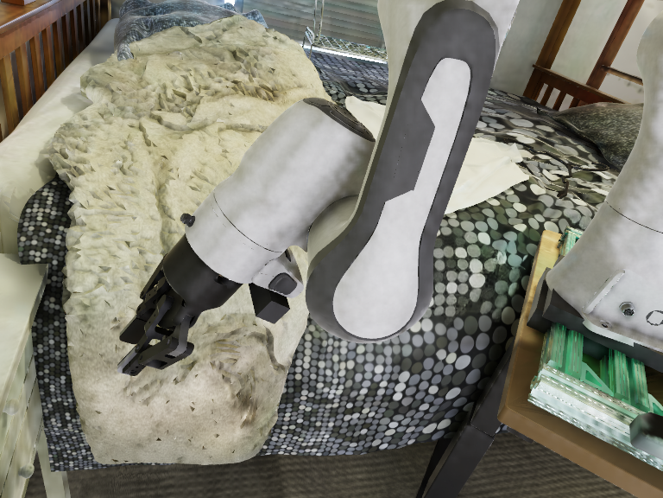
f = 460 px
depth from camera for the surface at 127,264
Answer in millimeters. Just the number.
606
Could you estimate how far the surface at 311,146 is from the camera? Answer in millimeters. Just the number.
371
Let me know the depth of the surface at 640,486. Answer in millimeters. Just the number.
483
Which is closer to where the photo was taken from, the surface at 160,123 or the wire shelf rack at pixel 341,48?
surface at 160,123
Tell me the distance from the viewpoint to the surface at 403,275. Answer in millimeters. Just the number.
336
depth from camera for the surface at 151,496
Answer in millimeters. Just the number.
1053
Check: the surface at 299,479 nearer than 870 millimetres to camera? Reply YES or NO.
NO
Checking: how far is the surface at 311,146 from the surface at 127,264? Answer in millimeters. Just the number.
360
